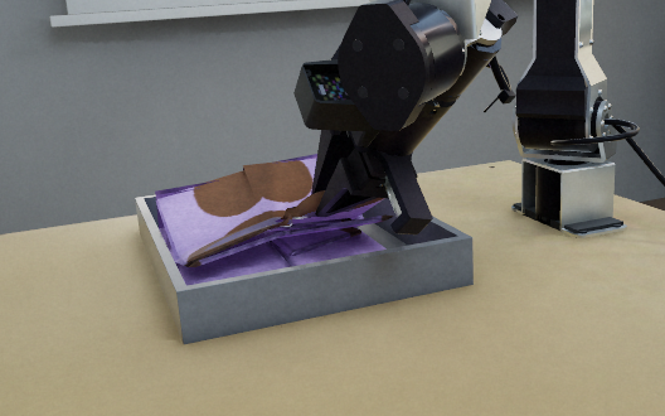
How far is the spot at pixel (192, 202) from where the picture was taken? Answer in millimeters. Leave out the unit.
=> 688
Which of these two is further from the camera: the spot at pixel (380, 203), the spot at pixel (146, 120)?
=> spot at pixel (146, 120)
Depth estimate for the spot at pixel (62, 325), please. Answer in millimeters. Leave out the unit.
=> 561
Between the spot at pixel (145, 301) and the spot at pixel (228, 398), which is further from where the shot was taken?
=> spot at pixel (145, 301)
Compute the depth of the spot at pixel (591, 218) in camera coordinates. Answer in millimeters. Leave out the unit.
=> 697
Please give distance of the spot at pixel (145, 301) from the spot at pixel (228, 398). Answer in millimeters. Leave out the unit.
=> 183
